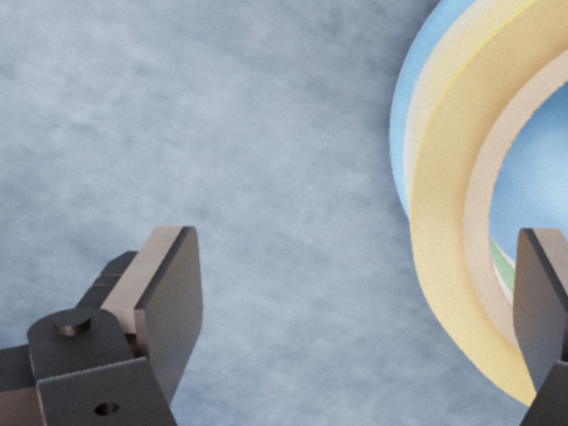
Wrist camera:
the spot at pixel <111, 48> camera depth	230 mm.
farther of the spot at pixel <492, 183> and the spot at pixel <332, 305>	The spot at pixel <332, 305>.
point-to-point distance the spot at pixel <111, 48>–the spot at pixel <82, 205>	48 mm.
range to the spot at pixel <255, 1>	221 mm.
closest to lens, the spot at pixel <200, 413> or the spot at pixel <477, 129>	The spot at pixel <477, 129>.
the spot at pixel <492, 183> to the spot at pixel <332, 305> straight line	93 mm.
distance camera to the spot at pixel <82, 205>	248 mm.
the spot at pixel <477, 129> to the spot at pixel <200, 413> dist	147 mm.
